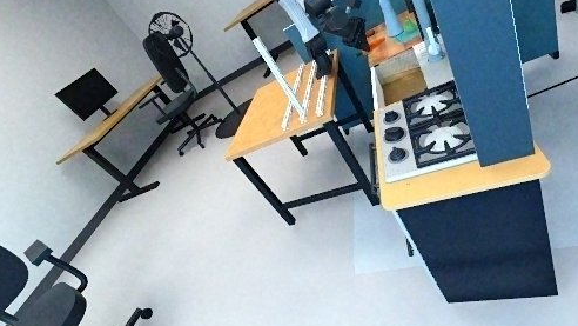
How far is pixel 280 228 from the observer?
1.583m

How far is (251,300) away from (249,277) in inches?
5.07

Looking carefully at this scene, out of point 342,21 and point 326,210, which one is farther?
point 326,210

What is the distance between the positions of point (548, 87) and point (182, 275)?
204.0cm

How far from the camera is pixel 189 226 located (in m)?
2.106

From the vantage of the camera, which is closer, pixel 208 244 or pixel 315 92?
pixel 315 92

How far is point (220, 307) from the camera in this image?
141.2cm

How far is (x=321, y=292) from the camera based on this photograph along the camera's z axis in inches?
46.85

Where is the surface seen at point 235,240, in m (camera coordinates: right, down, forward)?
(-0.309, 0.443, 1.713)

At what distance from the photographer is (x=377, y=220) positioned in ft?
4.239

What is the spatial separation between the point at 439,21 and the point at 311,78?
0.943 m

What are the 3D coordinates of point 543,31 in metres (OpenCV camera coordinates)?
(1.117, -0.580, 1.343)

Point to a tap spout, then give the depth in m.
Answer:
(390, 20), 0.889 m

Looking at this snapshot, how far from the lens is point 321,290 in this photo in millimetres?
1197

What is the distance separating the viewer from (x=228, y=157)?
128.1cm

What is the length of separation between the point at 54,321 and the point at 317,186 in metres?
1.287

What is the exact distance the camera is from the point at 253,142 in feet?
4.058

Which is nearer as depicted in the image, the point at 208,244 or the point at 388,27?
the point at 388,27
